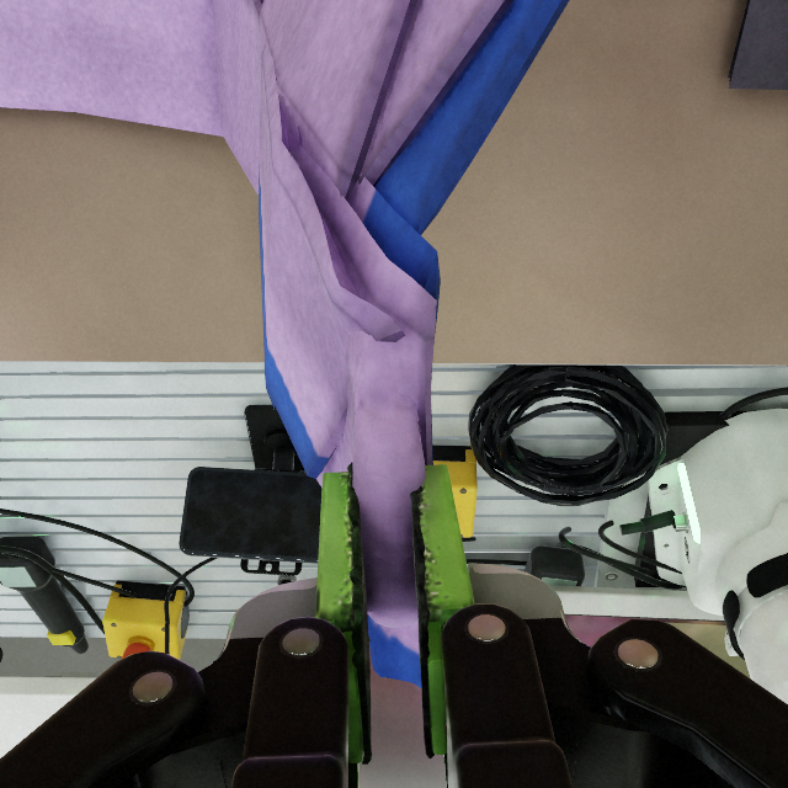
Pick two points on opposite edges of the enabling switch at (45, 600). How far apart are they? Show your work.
True size ≈ 3.6 cm
Endpoints: (33, 611), (61, 587)
Size in the image = √((61 − 33)² + (611 − 587)²) = 37 px
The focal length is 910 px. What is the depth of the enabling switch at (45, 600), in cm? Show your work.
Distance = focal length × true size / size in the image = 910 × 3.6 / 37 = 88.5 cm
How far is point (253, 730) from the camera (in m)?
0.107
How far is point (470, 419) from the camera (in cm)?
76.0
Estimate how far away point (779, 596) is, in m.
0.638
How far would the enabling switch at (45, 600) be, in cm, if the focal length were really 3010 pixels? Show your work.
Distance = focal length × true size / size in the image = 3010 × 3.6 / 37 = 292.9 cm
